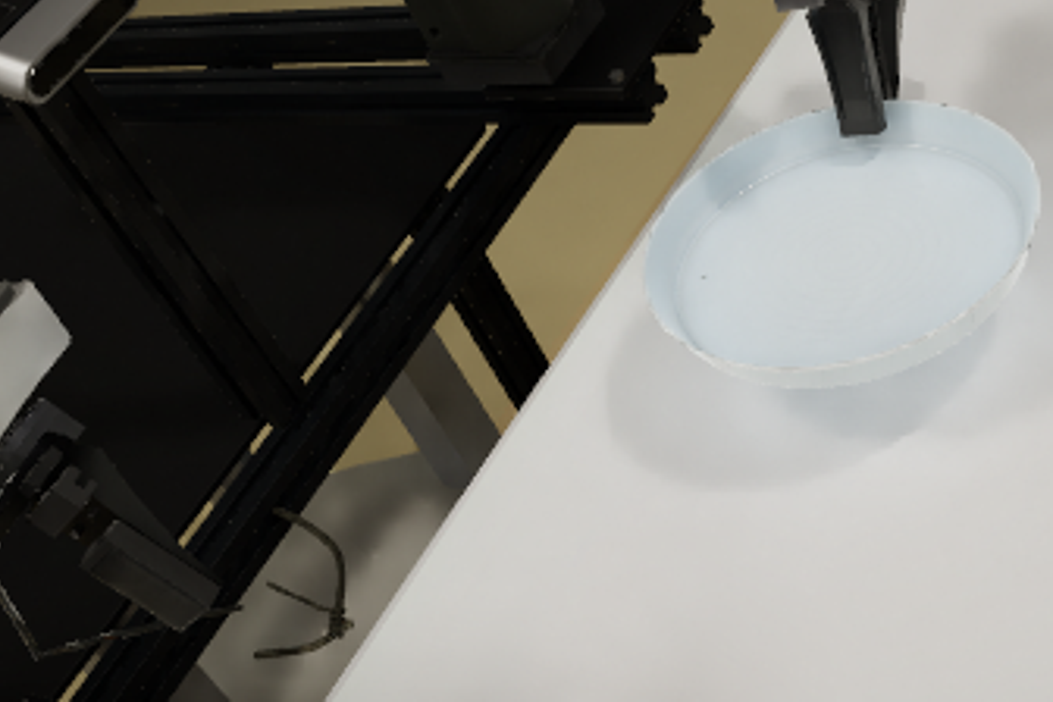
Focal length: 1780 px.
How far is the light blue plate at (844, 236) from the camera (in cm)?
77.8
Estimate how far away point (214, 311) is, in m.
0.97
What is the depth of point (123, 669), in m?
0.92
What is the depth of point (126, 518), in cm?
59.9
